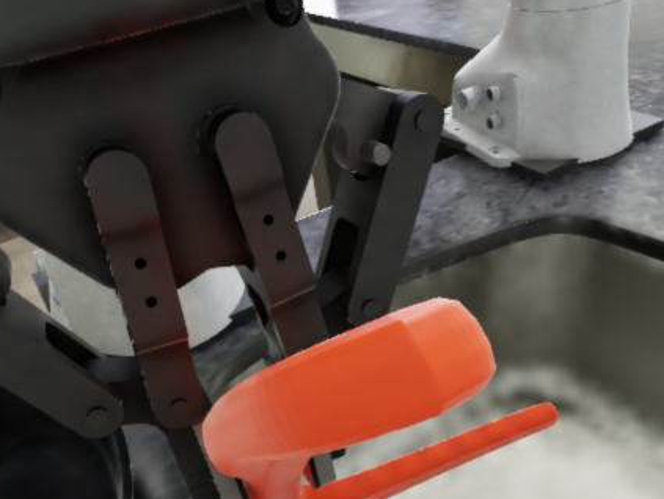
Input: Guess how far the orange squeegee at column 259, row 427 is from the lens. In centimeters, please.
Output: The depth of the orange squeegee at column 259, row 427 is 6.9 centimetres.
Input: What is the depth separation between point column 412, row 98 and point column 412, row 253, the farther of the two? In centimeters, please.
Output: The extra depth of point column 412, row 253 over point column 412, row 98 is 43.5 centimetres.
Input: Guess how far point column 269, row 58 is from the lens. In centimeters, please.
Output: In this image, the depth of point column 269, row 58 is roughly 14.7 centimetres.
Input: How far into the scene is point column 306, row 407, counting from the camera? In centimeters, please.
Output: The depth at point column 306, row 407 is 6.1 centimetres.
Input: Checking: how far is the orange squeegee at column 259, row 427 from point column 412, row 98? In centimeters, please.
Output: Between the orange squeegee at column 259, row 427 and point column 412, row 98, the distance is 11.0 centimetres.
